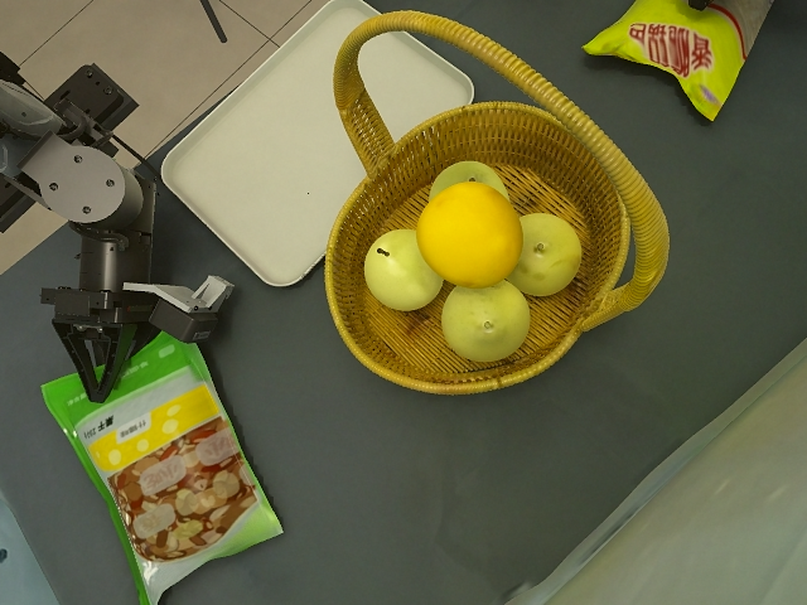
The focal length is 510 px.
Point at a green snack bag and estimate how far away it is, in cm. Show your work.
Location: (156, 425)
Edges: (101, 493), (234, 431)
Span in the image = √((234 - 101)² + (493 - 431)²) = 147 px
Real span ≈ 13.1 cm
Depth = focal length · real span / span in the image = 510 · 13.1 / 147 = 45.4 cm
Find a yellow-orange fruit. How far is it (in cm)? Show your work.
Location: (464, 232)
Edges: (433, 197), (509, 273)
Span in the image = √((509 - 433)² + (273 - 197)²) = 107 px
Real span ≈ 8.3 cm
Depth = focal length · real span / span in the image = 510 · 8.3 / 107 = 39.6 cm
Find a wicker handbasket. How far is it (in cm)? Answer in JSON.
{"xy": [594, 296], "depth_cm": 41.3}
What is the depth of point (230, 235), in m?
0.537
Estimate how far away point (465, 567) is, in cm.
43.3
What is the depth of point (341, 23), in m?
0.588
